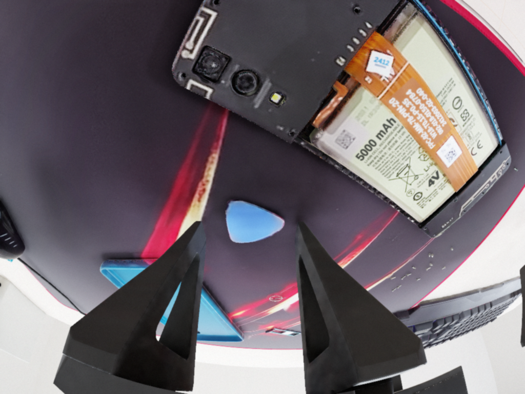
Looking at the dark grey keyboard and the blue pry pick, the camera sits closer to the blue pry pick.
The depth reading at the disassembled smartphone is 4.3 inches.
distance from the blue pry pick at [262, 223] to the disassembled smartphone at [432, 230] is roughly 3.9 inches
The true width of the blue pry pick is 1.1 inches.
